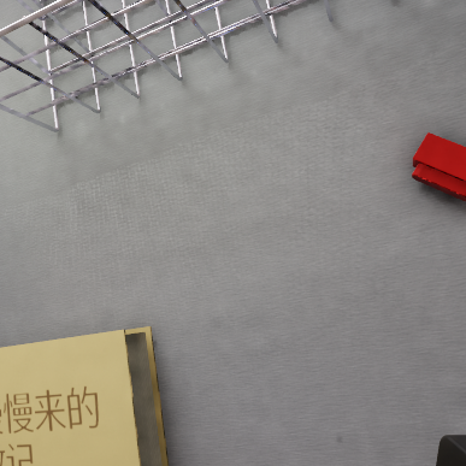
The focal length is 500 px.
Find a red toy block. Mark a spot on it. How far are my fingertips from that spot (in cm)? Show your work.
Where the fingertips would meet: pixel (178, 462), depth ~ 8.4 cm
Red toy block: pixel (461, 181), depth ~ 21.2 cm
Forward = object depth - fingertip depth = 21.2 - 8.4 = 12.8 cm
Right of the fingertips ~ 12.3 cm
Down from the fingertips ~ -6.0 cm
Distance = sqrt(forward**2 + right**2 + down**2) = sqrt(12.8**2 + 12.3**2 + (-6.0)**2) = 18.7 cm
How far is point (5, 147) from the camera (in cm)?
34.5
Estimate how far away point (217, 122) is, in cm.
27.8
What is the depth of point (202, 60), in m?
0.286
